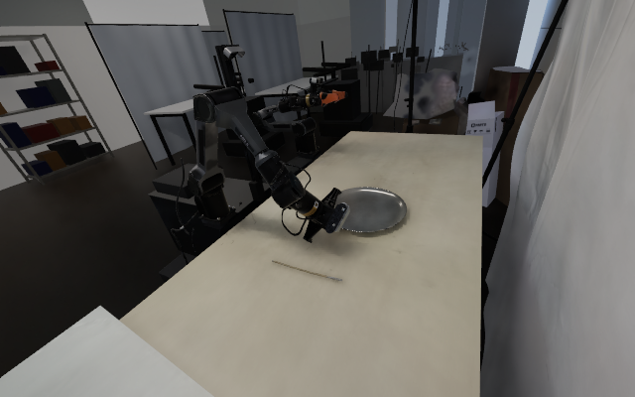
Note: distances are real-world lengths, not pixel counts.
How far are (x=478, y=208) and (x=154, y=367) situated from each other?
2.882 feet

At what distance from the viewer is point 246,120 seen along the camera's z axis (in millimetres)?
562

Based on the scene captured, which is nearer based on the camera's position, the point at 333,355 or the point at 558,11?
the point at 333,355

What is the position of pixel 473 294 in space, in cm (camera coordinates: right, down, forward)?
(32.2, 19.7, 52.6)

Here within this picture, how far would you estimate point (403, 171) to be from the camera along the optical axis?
40.66 inches

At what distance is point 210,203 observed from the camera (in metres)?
0.782

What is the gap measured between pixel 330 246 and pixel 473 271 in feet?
1.117

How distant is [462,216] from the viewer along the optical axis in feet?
2.435

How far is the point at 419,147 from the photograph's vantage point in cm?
122.5

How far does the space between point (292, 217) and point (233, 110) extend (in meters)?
0.398

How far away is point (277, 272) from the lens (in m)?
0.643

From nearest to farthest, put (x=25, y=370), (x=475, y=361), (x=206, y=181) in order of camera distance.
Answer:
(x=475, y=361) → (x=25, y=370) → (x=206, y=181)

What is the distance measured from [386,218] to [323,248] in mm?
220

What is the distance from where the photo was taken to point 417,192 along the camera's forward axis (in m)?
0.886

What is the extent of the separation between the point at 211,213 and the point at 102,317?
34.9 centimetres

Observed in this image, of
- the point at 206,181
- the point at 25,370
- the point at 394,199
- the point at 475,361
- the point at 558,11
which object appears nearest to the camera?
the point at 475,361

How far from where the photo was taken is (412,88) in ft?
5.201

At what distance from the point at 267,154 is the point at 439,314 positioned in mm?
477

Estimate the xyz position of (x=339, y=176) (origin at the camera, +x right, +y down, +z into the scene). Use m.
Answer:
(0.093, -0.093, 1.063)

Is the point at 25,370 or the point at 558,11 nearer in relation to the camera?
the point at 25,370

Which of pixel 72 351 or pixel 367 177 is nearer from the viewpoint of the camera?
pixel 72 351

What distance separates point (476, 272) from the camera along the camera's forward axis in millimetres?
571

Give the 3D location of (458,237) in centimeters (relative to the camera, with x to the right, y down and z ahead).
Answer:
(37.2, 10.3, 67.1)
